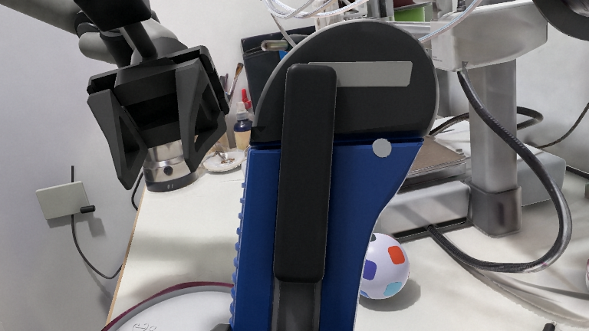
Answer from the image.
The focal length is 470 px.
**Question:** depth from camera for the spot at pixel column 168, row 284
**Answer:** 0.587 metres.

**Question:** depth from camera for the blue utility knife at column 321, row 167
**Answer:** 0.101 metres.

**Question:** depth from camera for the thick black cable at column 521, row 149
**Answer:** 0.401 metres.

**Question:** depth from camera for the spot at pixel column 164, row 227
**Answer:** 0.752 metres.

